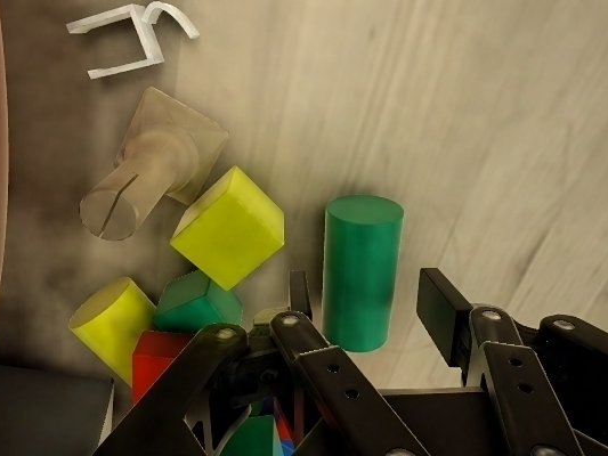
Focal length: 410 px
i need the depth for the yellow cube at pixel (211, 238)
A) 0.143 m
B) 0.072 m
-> A)
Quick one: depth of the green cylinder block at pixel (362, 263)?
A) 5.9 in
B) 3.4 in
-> A)
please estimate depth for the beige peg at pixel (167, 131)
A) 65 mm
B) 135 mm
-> B)
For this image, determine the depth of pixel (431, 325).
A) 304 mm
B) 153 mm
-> B)
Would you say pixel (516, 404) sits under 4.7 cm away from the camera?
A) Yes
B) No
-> B)
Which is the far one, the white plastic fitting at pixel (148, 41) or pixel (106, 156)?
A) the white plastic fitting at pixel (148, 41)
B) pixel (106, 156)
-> B)
